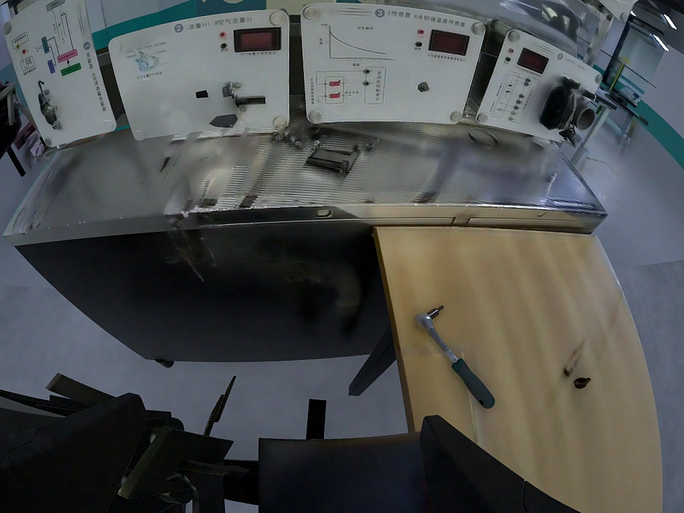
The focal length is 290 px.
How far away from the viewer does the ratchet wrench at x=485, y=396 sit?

30.6 cm

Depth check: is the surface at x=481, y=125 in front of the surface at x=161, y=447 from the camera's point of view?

nope

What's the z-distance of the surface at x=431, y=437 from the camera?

6.2 cm

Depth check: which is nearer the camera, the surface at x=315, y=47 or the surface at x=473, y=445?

the surface at x=473, y=445

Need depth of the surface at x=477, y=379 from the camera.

32.0 cm

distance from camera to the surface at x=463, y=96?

50.9 cm

